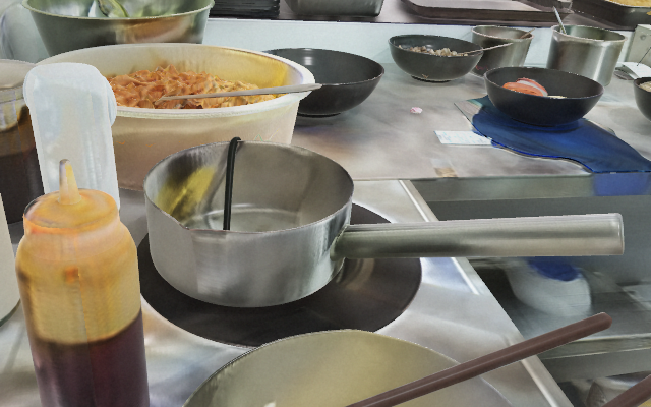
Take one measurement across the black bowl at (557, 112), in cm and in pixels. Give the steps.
Real size ≈ 17.6 cm
Edge pixels: (486, 91), (597, 103)
Apparent size = √((597 - 486)² + (103 - 91)²) = 112 px
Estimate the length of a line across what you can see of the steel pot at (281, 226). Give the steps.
Real size ≈ 37.7 cm
Edge pixels: (147, 223), (622, 223)
Apparent size = 622 - 147 = 475 px
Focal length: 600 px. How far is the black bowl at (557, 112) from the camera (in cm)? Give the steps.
Depth = focal length × real size / apparent size = 600 × 17.6 / 112 = 94.3 cm
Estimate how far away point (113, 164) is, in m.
0.44
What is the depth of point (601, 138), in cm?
99.2
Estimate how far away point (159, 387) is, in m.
0.45
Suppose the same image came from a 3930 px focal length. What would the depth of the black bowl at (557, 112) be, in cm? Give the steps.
Depth = focal length × real size / apparent size = 3930 × 17.6 / 112 = 617.6 cm
